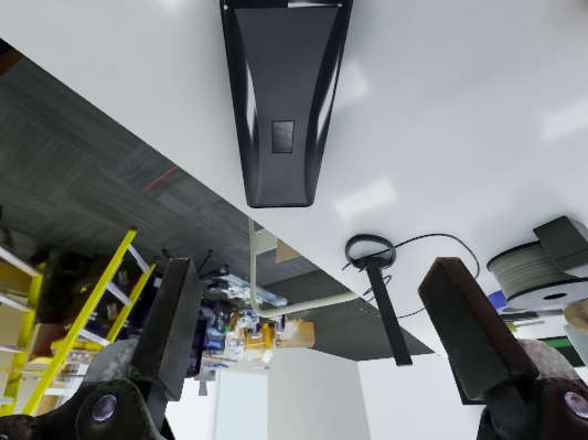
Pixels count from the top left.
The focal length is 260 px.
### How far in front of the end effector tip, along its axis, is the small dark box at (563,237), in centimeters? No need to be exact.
10cm or so.

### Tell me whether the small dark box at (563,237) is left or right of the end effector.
right

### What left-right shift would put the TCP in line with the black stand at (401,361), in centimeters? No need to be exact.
Just about 10cm right.

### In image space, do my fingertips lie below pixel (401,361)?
No.

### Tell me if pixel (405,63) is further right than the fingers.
Yes

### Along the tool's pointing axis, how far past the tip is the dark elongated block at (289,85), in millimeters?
Around 54mm forward.

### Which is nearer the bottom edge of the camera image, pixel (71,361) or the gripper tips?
Pixel (71,361) is nearer the bottom of the camera image than the gripper tips.

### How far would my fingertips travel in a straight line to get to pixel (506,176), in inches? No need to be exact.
Pixel (506,176) is 8in away.

